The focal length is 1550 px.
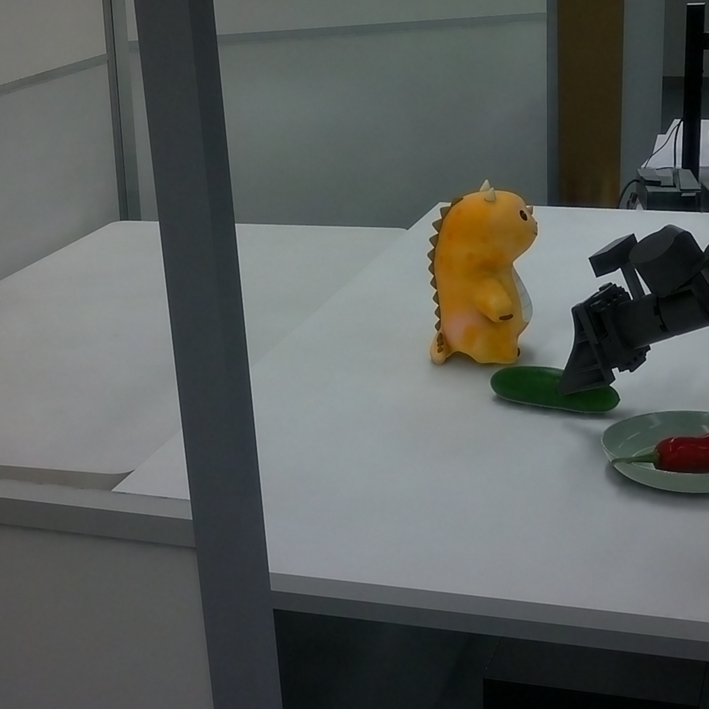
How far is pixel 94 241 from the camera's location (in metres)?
2.853

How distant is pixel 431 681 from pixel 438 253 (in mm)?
1006

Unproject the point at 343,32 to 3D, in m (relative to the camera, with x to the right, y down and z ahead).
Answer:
(-0.022, -0.682, 3.279)

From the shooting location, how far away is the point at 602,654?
266.9 cm

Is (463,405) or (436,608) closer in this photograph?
(436,608)

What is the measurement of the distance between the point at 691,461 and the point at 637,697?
3.260ft

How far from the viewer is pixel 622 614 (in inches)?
55.34

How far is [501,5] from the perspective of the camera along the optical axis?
3.385m

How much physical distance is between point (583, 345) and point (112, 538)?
1.009 m

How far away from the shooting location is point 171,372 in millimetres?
2102

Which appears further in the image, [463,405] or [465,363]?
[465,363]

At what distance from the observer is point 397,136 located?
3.390m

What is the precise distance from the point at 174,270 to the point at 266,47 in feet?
8.096

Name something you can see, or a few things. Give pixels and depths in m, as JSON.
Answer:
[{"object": "orange toy dinosaur", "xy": [464, 267], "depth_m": 2.046}]

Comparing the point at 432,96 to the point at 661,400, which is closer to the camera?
the point at 661,400

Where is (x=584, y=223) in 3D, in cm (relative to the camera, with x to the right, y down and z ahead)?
(42.0, -23.9, 282.3)

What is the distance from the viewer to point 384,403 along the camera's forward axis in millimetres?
1950

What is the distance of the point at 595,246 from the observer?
266.3 cm
